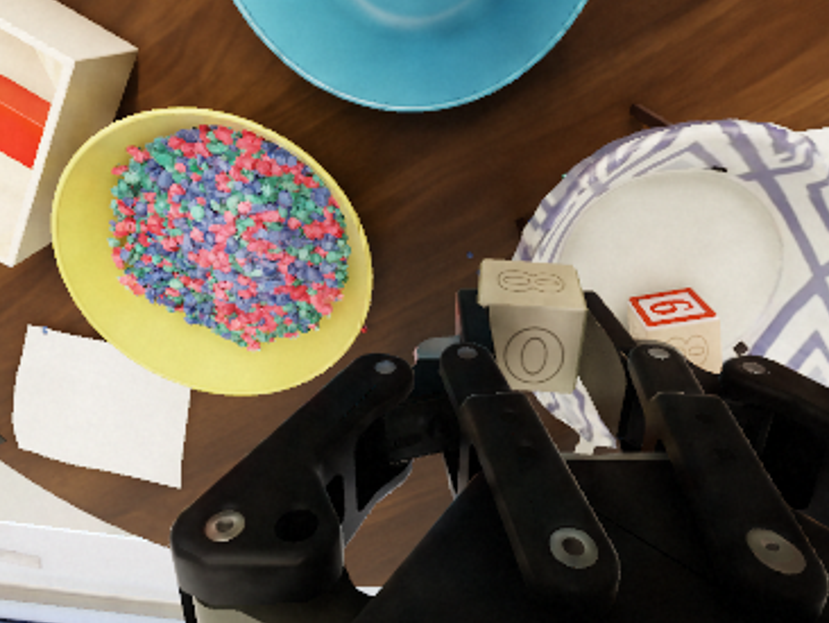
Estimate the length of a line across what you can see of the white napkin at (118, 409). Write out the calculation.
True size: about 12.8 cm
Opposite edges: (16, 386), (185, 425)
Apparent size = sqrt((185 - 16)^2 + (425 - 386)^2) = 173 px
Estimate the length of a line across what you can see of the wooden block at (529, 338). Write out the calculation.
True size: about 3.8 cm
Opposite edges: (526, 389), (534, 263)
Apparent size = sqrt((534 - 526)^2 + (389 - 263)^2) = 126 px
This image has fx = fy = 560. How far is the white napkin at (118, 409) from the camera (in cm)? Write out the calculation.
Depth = focal length * true size / apparent size = 560 * 12.8 / 173 = 41.4 cm
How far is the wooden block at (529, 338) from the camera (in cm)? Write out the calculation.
Depth = focal length * true size / apparent size = 560 * 3.8 / 126 = 16.9 cm
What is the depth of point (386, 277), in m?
0.385
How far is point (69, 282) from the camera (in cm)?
31.7
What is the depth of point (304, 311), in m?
0.349
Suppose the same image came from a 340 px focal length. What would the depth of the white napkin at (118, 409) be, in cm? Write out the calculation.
Depth = focal length * true size / apparent size = 340 * 12.8 / 173 = 25.2 cm
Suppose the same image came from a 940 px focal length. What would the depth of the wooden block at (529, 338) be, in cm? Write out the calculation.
Depth = focal length * true size / apparent size = 940 * 3.8 / 126 = 28.3 cm
